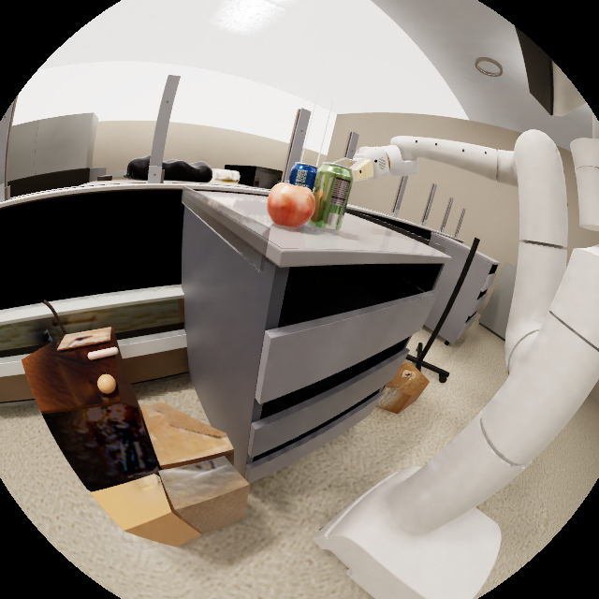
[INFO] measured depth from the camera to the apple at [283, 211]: 344 millimeters.
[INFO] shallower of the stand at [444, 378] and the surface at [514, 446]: The surface at [514, 446].
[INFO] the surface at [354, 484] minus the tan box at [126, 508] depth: 526 millimeters.
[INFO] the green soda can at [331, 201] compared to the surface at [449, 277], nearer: The green soda can at [331, 201].
